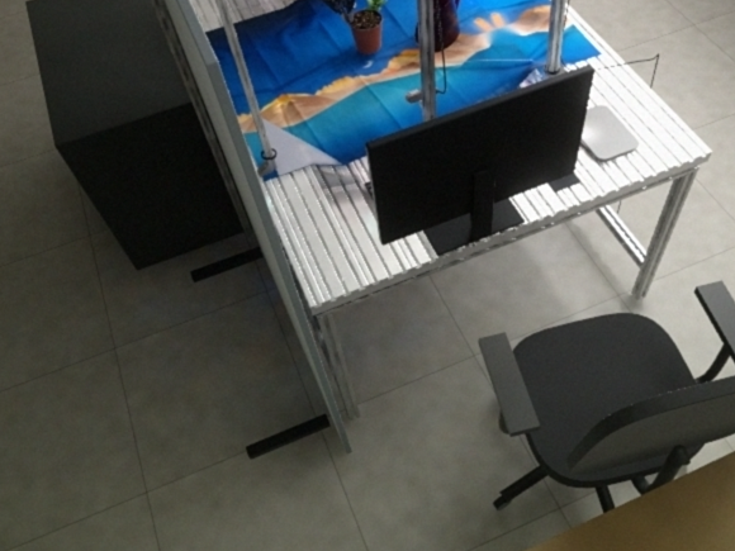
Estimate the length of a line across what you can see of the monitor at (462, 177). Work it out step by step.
Physical span ≈ 53.9 cm
Opposite edges: (375, 208), (581, 136)
Span in the image = √((581 - 375)² + (208 - 136)²) = 218 px
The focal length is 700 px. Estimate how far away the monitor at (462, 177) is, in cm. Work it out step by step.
Distance from the camera = focal length · physical span / span in the image = 700 · 53.9 / 218 = 173.1 cm
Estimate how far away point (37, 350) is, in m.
2.626
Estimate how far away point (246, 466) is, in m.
2.321
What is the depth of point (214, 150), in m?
2.413
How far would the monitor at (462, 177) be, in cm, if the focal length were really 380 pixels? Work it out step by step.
Distance from the camera = focal length · physical span / span in the image = 380 · 53.9 / 218 = 94.0 cm
